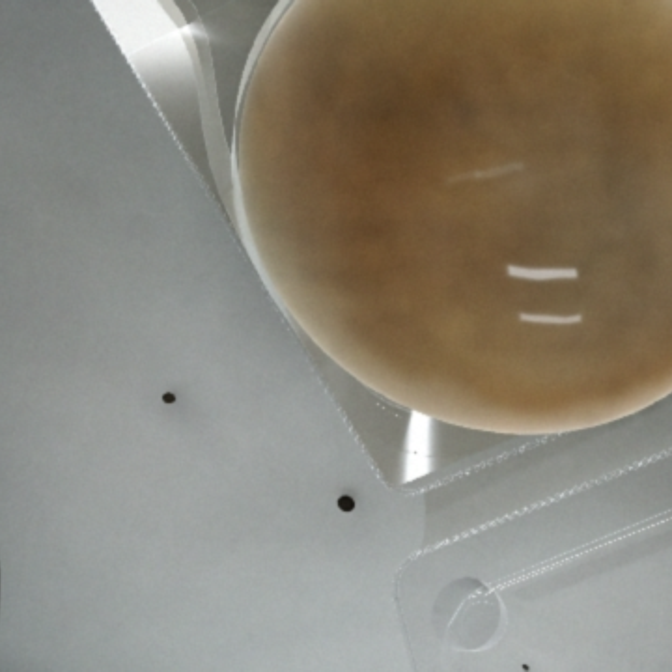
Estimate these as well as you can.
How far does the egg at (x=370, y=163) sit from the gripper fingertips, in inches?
The egg at (x=370, y=163) is 1.1 in away.
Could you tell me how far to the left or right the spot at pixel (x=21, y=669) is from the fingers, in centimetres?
Approximately 6.7 cm left.
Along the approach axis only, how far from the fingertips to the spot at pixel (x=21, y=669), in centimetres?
8.6 cm or so.
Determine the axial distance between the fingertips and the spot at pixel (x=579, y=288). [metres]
0.018 m from the fingertips.
